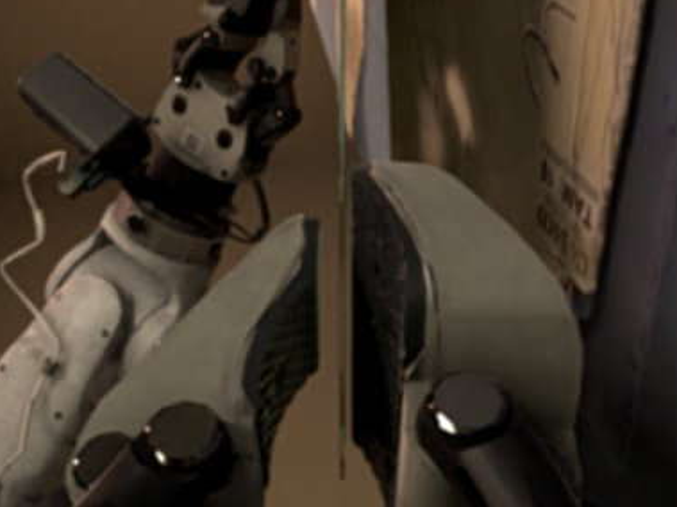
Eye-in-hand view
Along the viewing direction, how far away is the surface at (549, 295)?
1. 1.7 cm
2. 8.5 cm
3. 5.0 cm
4. 2.9 cm
2.
Is it the case that the surface at (150, 497) lies farther from the camera than the surface at (509, 36)?
1. No
2. Yes
1.
The surface at (672, 352) and the surface at (606, 452): how much farther off is the second one?
1. 26.1 cm
2. 12.8 cm
3. 6.2 cm
4. 3.0 cm
4.
